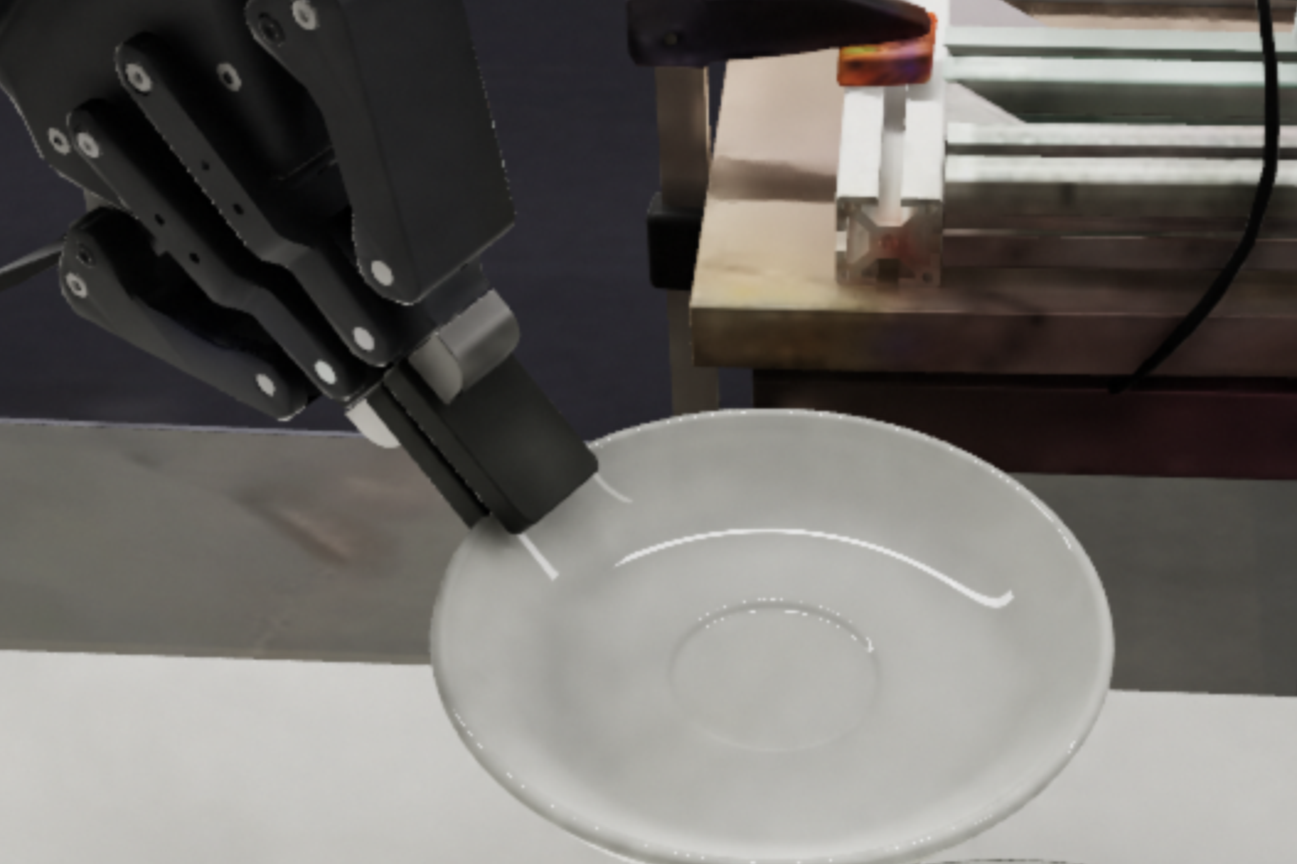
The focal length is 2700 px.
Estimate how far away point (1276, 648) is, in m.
1.920
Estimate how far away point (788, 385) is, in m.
0.972
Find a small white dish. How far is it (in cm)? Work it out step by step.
Pixel: (673, 641)
Edge pixels: (431, 647), (1114, 647)
Size in the image = 1114 - 431 = 683 px
Real size ≈ 12.0 cm
Depth = focal length · real size / size in the image = 2700 · 12.0 / 683 = 47.4 cm
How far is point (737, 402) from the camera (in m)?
2.130
